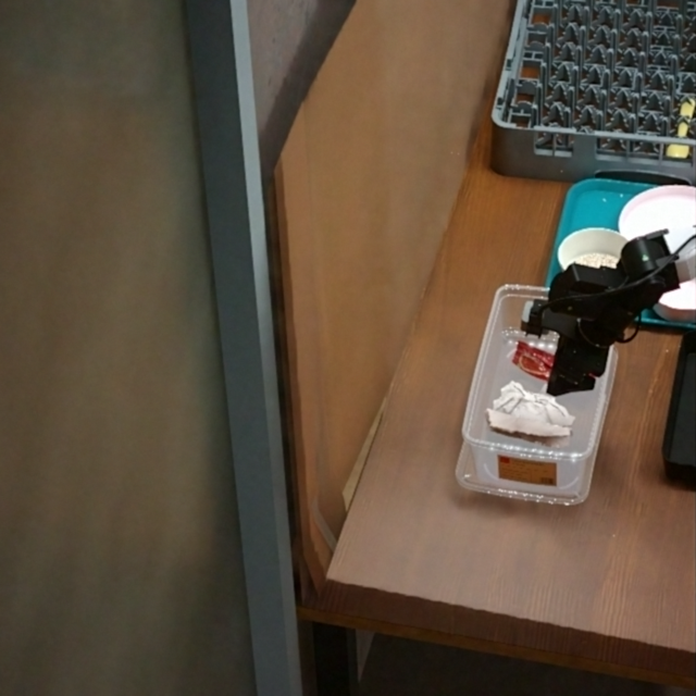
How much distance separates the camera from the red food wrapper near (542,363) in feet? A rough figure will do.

12

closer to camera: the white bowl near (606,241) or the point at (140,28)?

point at (140,28)

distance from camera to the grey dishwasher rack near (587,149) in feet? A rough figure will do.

13

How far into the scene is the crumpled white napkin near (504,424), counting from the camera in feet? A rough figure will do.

12

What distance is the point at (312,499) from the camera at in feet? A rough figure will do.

11

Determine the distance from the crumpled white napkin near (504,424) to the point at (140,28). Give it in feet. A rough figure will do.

4

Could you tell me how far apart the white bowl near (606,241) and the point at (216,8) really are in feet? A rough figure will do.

5

